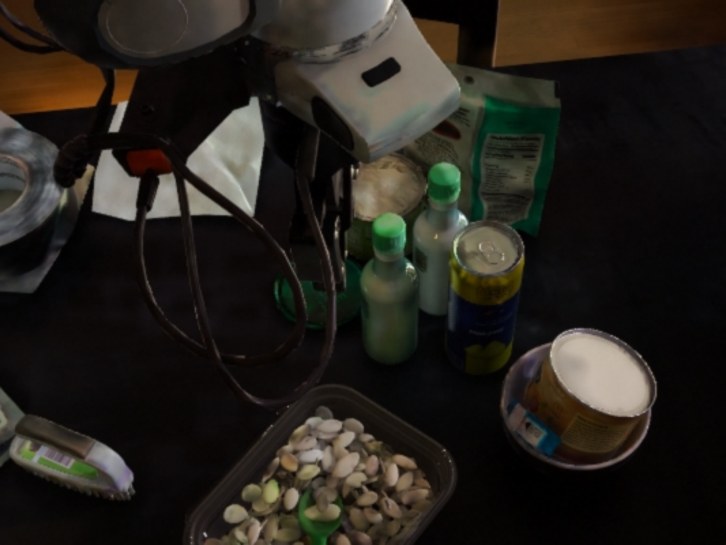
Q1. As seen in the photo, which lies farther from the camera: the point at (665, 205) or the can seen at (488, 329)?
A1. The point at (665, 205)

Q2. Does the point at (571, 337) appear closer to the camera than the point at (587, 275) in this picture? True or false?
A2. True

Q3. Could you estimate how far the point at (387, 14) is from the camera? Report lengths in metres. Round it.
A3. 0.57 m

